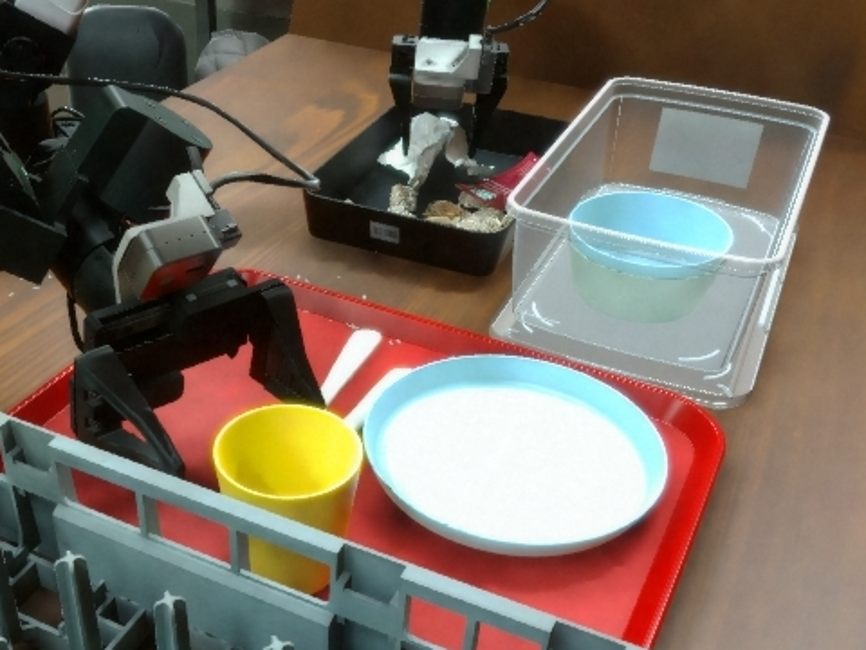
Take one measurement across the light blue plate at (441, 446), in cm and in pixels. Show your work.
Physical span ≈ 18.5 cm
Edge pixels: (366, 455), (667, 455)
Span in the image = 667 − 366 = 301 px
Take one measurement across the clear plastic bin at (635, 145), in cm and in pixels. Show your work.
Physical span ≈ 18.9 cm
Edge pixels: (527, 176), (786, 250)
Span in the image = √((786 − 527)² + (250 − 176)²) = 269 px
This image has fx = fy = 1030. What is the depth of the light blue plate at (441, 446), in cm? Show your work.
Distance from the camera = focal length × physical span / span in the image = 1030 × 18.5 / 301 = 63.3 cm
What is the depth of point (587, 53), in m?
1.189
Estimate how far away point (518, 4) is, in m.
1.198
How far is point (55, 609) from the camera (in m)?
0.556
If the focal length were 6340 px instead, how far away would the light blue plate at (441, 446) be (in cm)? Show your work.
Distance from the camera = focal length × physical span / span in the image = 6340 × 18.5 / 301 = 389.7 cm
